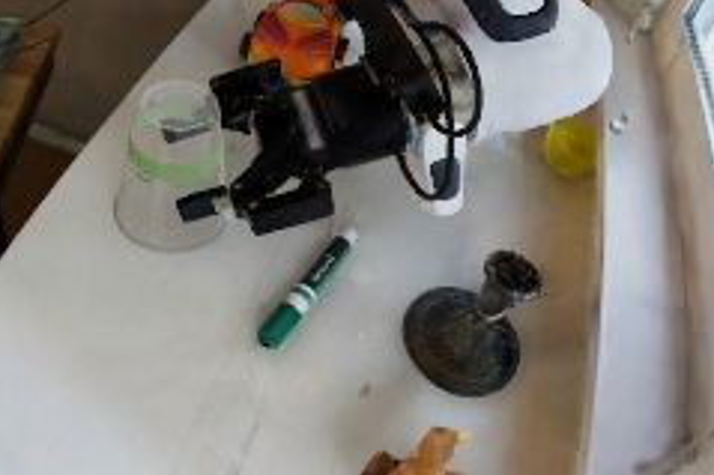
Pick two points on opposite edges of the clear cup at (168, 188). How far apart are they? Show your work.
True size ≈ 12.7 cm
Edges: (165, 80), (171, 253)
Size in the image = √((171 - 165)² + (253 - 80)²) = 173 px
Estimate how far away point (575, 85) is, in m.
0.454
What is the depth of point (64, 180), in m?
0.530
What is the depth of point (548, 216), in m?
0.591
